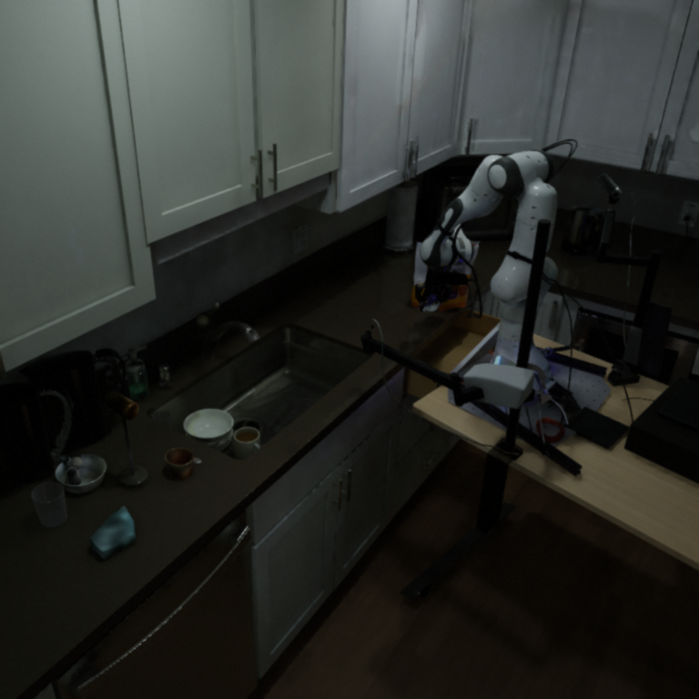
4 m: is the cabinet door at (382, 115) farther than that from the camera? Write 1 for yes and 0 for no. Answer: 0
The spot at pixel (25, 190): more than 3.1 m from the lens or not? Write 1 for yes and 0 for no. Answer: 0
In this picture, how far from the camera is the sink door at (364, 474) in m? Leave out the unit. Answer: 2.48
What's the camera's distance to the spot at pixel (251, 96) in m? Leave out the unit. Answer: 1.84
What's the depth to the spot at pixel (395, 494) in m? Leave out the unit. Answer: 2.80
